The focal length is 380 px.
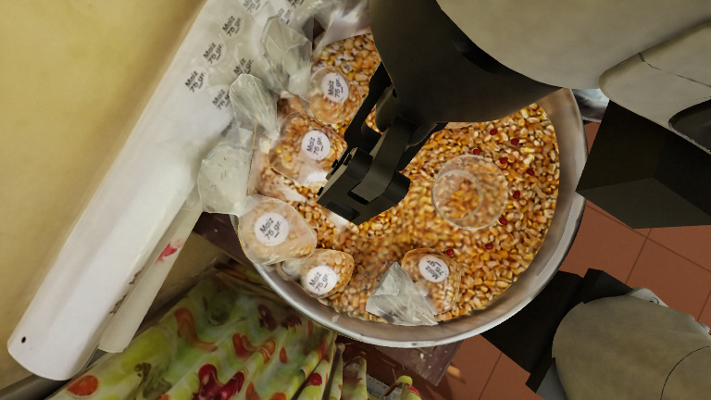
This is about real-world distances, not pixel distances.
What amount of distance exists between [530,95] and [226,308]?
0.907 meters

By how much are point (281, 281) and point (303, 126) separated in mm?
161

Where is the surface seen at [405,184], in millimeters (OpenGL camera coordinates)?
(19, 6, -143)

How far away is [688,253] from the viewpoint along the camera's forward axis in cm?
126.7

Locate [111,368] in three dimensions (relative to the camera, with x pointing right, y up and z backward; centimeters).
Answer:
(-32.4, -22.4, -50.5)

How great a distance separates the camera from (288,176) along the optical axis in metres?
0.396

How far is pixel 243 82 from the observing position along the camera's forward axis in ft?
1.170

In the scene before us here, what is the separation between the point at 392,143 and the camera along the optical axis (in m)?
0.147

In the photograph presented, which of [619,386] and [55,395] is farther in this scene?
[55,395]

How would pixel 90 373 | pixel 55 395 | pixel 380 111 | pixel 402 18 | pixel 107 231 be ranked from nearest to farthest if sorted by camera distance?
1. pixel 402 18
2. pixel 380 111
3. pixel 107 231
4. pixel 55 395
5. pixel 90 373

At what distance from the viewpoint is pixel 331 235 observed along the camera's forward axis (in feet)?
1.455

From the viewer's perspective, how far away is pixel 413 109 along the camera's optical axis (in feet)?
0.454

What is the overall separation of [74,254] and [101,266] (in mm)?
27

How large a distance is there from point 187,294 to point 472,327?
640mm

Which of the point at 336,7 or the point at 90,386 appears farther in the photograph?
the point at 90,386

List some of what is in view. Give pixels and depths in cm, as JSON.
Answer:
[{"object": "clear plastic cup", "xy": [455, 173], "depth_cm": 44.3}, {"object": "round metal bowl", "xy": [552, 246], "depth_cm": 39.9}, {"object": "plastic bag", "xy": [195, 167], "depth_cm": 32.0}]

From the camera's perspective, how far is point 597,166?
11.8 cm

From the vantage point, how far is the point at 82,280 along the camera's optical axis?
34.2 cm
